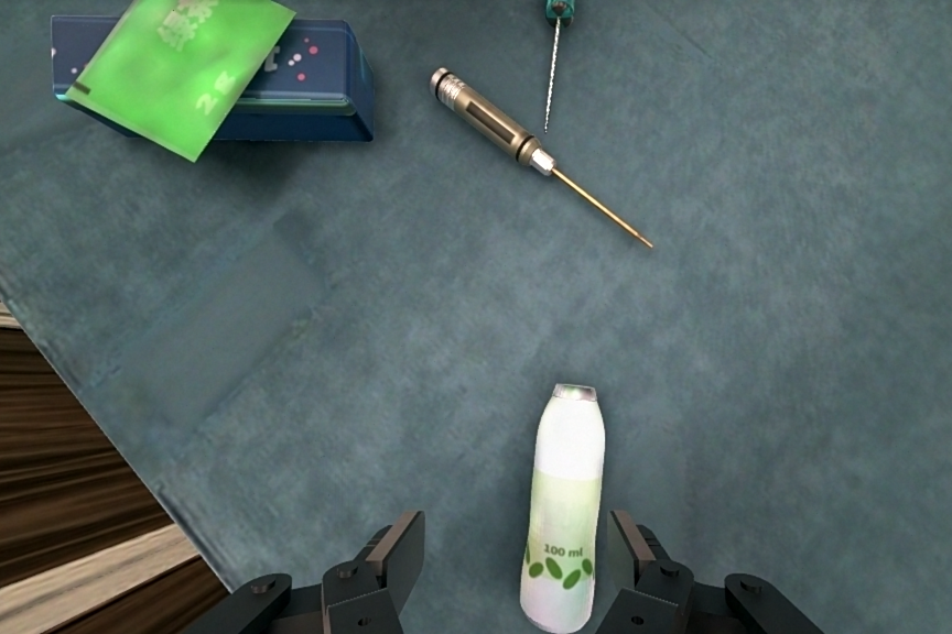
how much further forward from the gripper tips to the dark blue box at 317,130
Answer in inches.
Roughly 2.7 inches.
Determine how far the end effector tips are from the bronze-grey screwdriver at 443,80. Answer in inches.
Roughly 9.8 inches.
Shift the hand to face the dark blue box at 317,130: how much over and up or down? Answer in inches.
Left by 4.9 inches, up by 8.1 inches.
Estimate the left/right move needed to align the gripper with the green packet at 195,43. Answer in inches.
Left by 6.8 inches.
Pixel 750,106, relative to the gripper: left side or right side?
Right.
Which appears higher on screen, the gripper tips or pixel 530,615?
The gripper tips.
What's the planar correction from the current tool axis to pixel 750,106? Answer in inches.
Right by 6.0 inches, up by 9.2 inches.
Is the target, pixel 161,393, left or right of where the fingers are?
Left.
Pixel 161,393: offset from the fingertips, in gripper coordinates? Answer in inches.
Left by 8.3 inches, up by 1.8 inches, forward by 2.9 inches.
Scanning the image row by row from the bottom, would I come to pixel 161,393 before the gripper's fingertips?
No.
